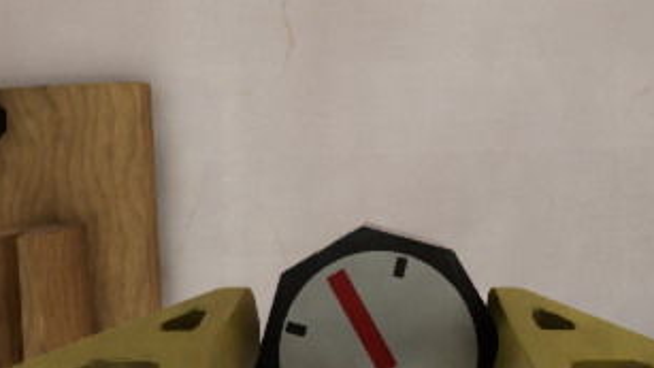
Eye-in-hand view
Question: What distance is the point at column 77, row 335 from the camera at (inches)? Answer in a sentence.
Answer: Seen from the camera, the point at column 77, row 335 lies at a depth of 10.8 inches.

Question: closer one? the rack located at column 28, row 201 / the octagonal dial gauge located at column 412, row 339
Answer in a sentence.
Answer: The rack located at column 28, row 201 and the octagonal dial gauge located at column 412, row 339 differ in depth, and the closer of them is the octagonal dial gauge.

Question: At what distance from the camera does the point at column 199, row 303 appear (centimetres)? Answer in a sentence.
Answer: From the lens, the point at column 199, row 303 is about 8.1 centimetres away.

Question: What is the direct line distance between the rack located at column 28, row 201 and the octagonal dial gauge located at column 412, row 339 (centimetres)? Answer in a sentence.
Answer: Measured in 3D, the distance from the rack located at column 28, row 201 to the octagonal dial gauge located at column 412, row 339 is 25.7 centimetres.

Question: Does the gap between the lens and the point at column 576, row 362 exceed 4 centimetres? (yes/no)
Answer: yes

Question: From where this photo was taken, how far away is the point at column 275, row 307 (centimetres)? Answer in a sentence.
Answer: Along the camera's viewing axis, the point at column 275, row 307 is 8.3 centimetres out.

